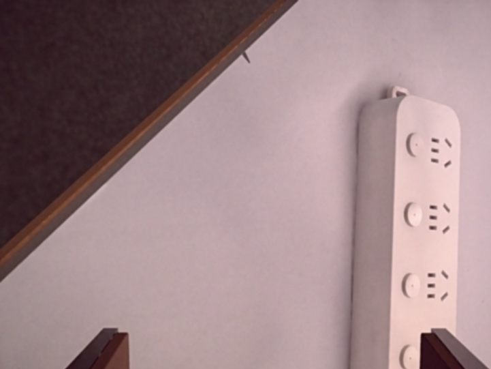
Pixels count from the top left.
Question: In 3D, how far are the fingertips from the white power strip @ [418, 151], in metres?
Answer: 0.242 metres

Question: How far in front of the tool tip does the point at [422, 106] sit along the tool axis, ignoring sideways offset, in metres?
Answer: 0.231 metres

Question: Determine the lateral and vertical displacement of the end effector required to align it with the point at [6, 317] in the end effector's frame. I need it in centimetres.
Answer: Left 10.6 centimetres; down 1.7 centimetres

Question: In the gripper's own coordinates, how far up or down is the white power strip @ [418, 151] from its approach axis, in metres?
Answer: Up 0.044 metres

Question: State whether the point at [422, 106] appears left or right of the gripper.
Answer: Right

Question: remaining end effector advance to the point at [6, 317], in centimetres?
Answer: 8.8 centimetres

